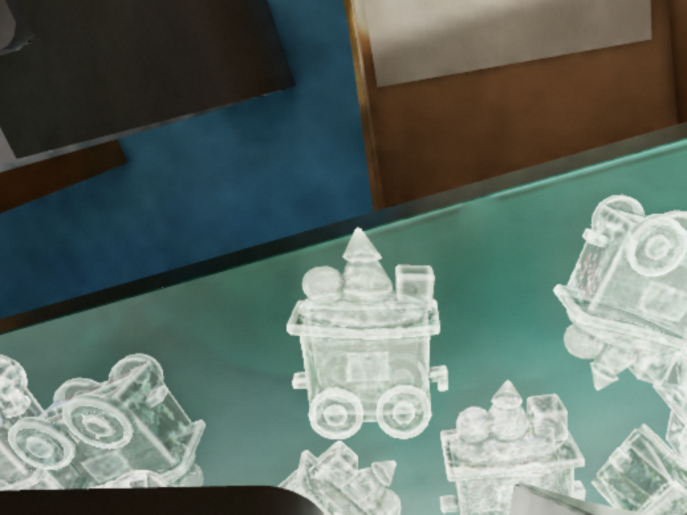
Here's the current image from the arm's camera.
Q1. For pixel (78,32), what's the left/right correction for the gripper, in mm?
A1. 155 millimetres left

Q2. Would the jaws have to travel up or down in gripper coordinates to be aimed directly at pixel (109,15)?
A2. up

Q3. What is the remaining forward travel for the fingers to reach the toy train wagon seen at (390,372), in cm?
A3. 6.1 centimetres

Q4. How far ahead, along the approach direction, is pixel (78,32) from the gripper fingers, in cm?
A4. 19.7 centimetres

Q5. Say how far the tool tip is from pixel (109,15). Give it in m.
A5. 0.313 metres

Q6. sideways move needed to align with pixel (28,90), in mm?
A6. 147 millimetres left

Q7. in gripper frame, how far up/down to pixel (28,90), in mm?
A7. 91 millimetres up

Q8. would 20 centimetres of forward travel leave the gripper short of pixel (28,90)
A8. no

